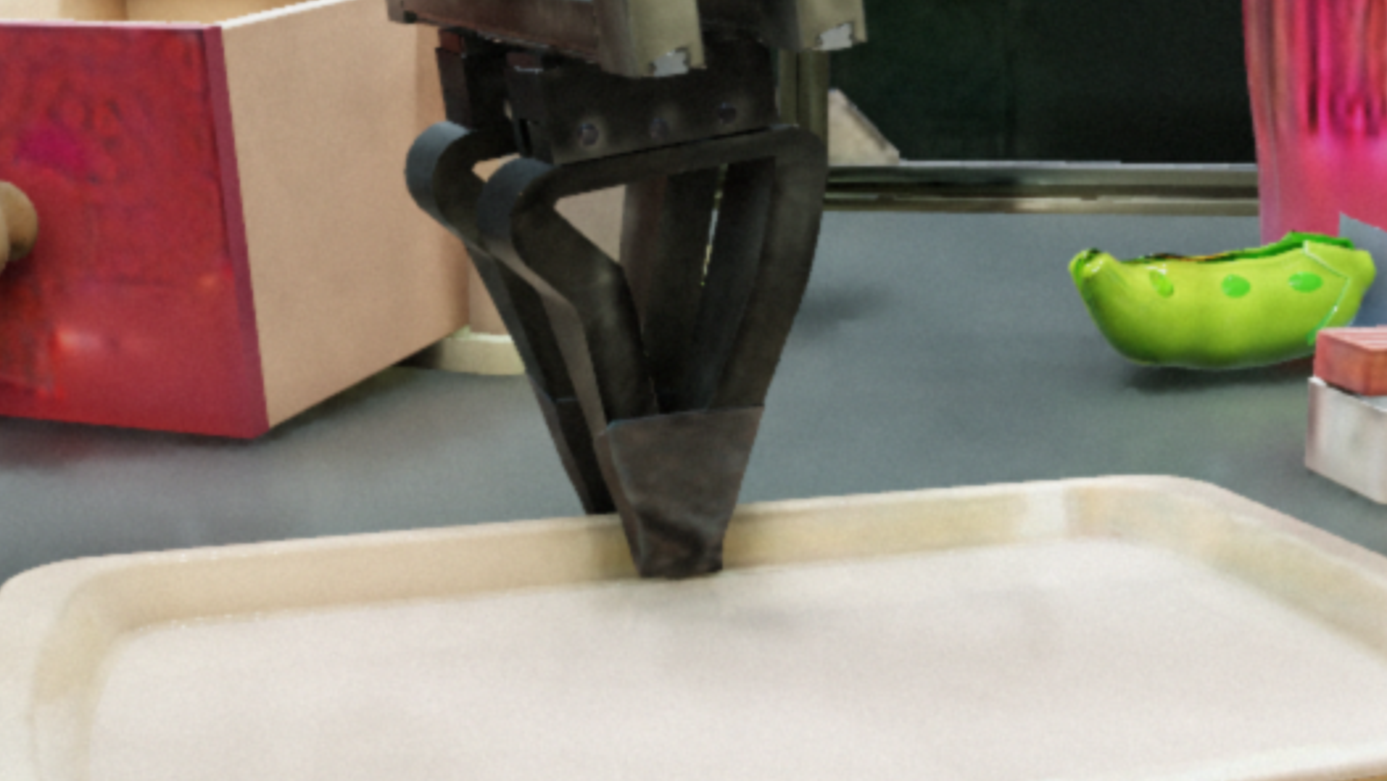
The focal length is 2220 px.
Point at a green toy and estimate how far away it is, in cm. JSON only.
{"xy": [1256, 296], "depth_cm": 57.6}
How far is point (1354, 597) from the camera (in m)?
0.37
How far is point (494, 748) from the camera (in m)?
0.31
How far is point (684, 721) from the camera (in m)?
0.32
